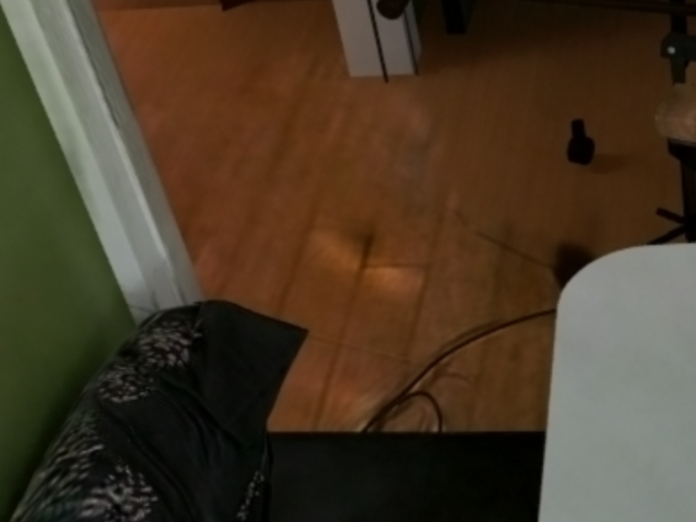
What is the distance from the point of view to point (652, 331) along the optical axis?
1373 mm

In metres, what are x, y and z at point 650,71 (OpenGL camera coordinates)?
(0.701, 0.438, -3.101)

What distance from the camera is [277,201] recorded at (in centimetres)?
299.5

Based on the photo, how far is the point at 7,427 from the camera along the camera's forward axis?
1.470 meters

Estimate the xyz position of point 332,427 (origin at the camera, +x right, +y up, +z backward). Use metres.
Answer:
(-0.026, -0.292, -2.417)

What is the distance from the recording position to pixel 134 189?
5.496ft

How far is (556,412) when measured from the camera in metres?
1.313

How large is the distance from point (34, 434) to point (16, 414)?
4.2 cm

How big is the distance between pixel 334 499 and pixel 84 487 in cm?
32.2

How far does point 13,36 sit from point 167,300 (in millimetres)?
407

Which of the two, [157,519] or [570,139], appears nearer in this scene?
[157,519]

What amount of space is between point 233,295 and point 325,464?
1176 mm

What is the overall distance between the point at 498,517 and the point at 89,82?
26.57 inches

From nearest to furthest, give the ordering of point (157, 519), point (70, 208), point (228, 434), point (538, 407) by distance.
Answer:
point (157, 519) < point (228, 434) < point (70, 208) < point (538, 407)

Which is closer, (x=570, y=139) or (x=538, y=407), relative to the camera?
(x=538, y=407)

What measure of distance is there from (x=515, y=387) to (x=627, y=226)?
484mm

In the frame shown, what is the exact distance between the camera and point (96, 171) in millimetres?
1587

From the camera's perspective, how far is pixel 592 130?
9.726ft

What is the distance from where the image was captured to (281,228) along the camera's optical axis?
291.4cm

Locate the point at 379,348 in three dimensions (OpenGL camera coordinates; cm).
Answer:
(5.9, -16.4, -255.1)

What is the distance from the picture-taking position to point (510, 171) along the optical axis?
290.7 centimetres

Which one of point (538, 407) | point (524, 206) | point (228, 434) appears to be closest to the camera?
point (228, 434)
